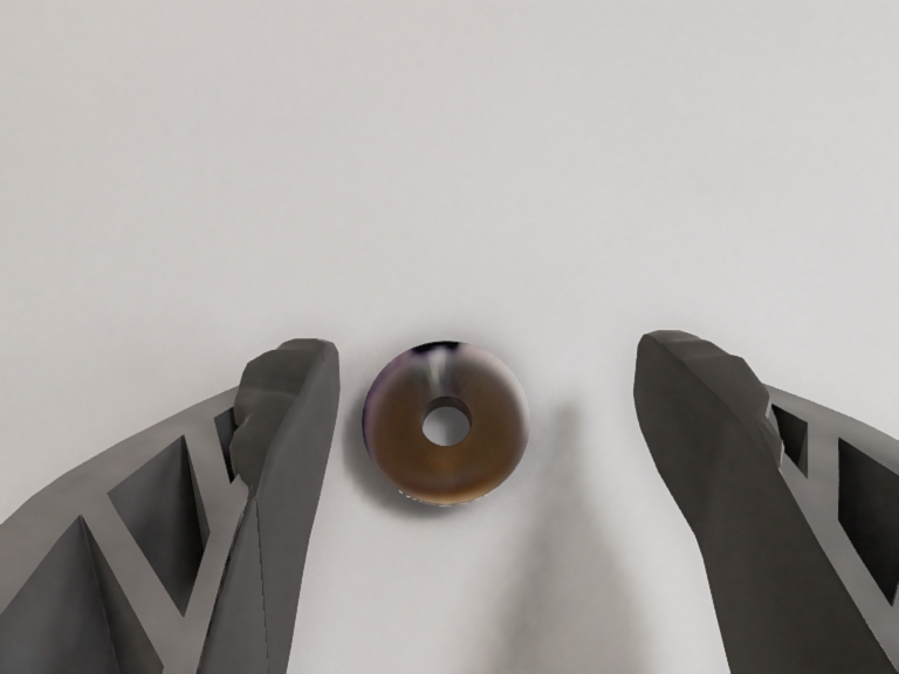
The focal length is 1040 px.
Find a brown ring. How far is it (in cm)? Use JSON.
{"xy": [489, 462], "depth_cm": 12.9}
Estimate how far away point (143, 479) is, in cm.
8.6
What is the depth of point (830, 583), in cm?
7.1
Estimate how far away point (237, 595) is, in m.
0.074
